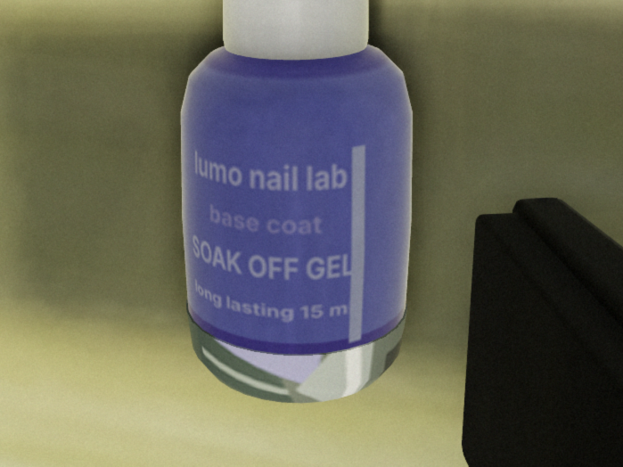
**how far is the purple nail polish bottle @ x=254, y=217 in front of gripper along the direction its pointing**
~2.9cm

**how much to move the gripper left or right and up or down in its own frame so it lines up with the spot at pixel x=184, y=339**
0.3cm to the left and 3.3cm down

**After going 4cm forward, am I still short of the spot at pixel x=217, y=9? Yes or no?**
yes

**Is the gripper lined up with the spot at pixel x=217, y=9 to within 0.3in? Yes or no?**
no

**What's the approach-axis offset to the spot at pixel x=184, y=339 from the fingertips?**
~6.1cm

